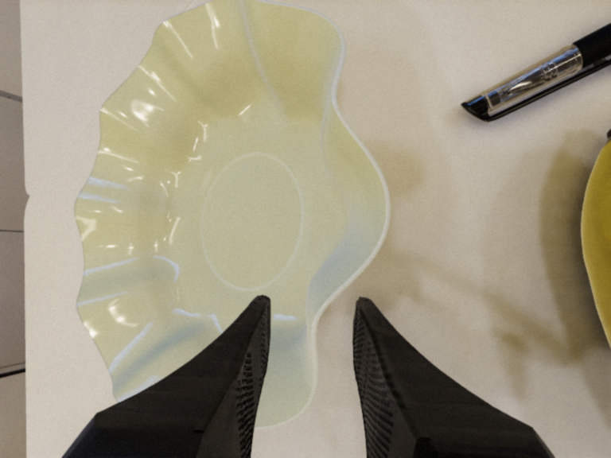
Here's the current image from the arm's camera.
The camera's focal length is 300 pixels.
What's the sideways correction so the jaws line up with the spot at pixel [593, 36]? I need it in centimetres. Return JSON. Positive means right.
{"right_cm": 9.6}
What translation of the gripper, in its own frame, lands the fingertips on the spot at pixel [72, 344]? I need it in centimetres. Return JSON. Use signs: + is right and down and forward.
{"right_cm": -26.1, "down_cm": 15.7, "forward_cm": 15.8}
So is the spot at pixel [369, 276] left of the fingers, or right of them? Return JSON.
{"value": "right"}
